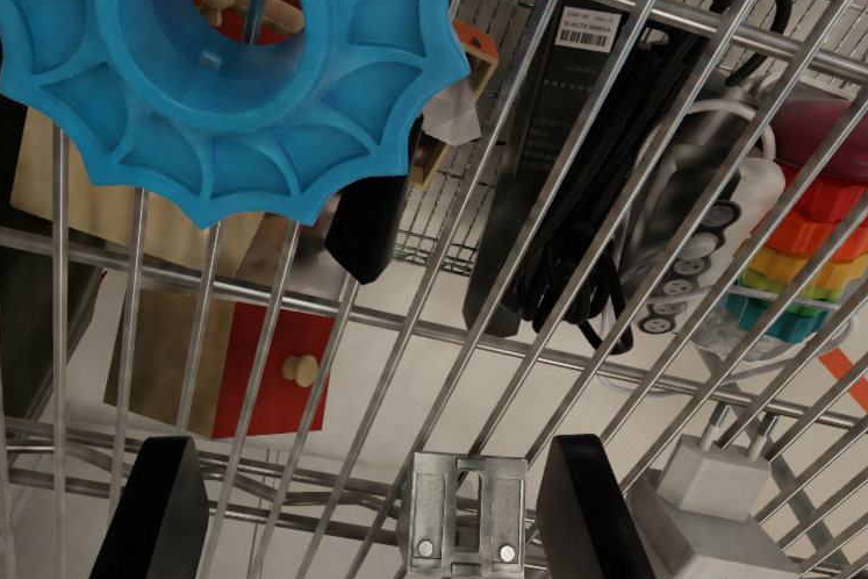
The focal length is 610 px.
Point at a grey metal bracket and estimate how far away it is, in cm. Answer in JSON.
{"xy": [500, 516], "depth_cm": 20.5}
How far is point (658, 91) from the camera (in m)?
0.61
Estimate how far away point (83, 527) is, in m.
1.09
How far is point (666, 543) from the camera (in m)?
0.20
